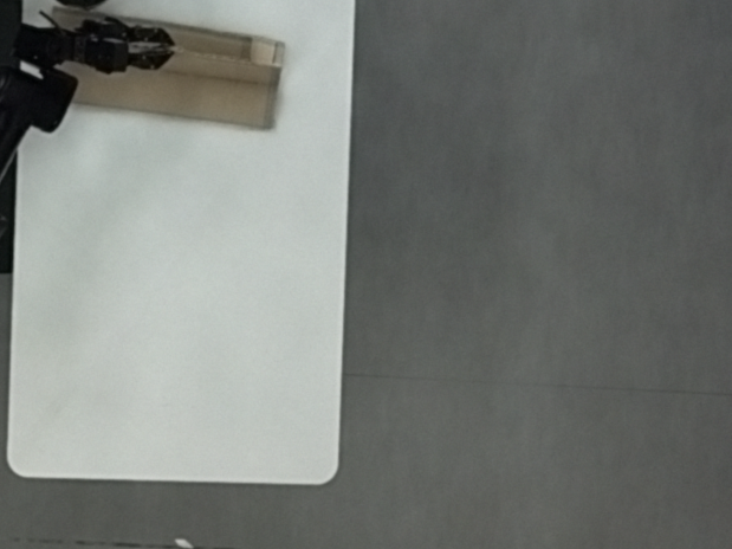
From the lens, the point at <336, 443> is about 214cm away.
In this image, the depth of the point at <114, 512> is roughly 286cm.
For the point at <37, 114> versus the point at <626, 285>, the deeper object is the point at <626, 285>.
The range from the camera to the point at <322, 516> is 295cm.
